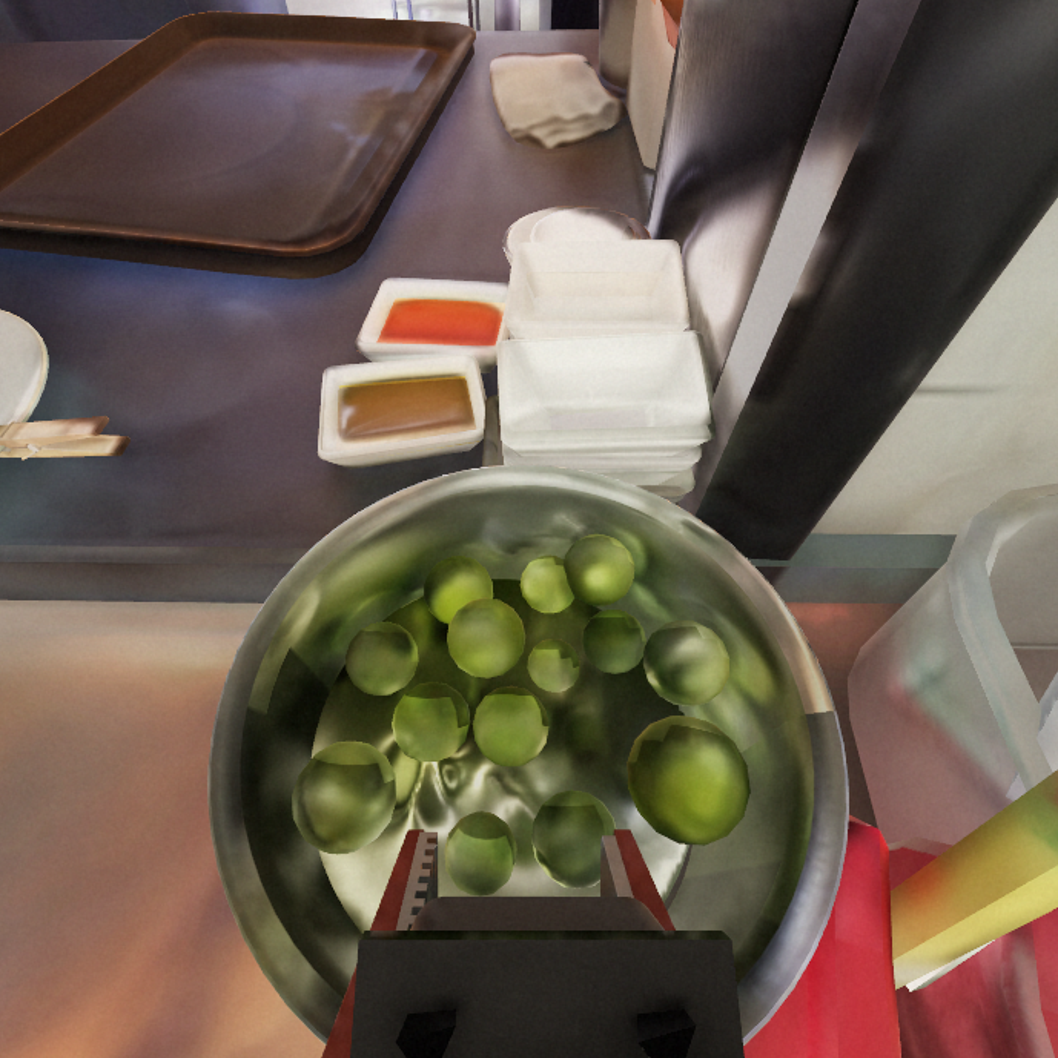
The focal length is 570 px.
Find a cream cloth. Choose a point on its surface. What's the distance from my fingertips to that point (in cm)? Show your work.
Where the fingertips would meet: at (519, 871), depth ~ 12.8 cm
Cream cloth: at (539, 95), depth ~ 52.2 cm
Forward = object depth - fingertip depth = 52.2 - 12.8 = 39.4 cm
Right of the fingertips ~ 2.7 cm
Down from the fingertips ~ -46.8 cm
Straight-line distance = sqrt(forward**2 + right**2 + down**2) = sqrt(39.4**2 + 2.7**2 + (-46.8)**2) = 61.2 cm
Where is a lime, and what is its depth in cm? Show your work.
Pixel: (682, 757)
Edges: (649, 825), (726, 735)
Size in the image = sqrt((726 - 649)**2 + (825 - 735)**2) = 118 px
Physical size ~ 3.2 cm
Depth = focal length * physical size / size in the image = 570 * 3.2 / 118 = 15.5 cm
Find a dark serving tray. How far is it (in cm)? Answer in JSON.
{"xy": [306, 169], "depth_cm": 46.8}
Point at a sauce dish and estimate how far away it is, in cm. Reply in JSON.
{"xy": [654, 416], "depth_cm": 23.8}
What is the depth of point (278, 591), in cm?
16.8
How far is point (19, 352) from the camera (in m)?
0.324
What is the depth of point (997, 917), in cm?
11.6
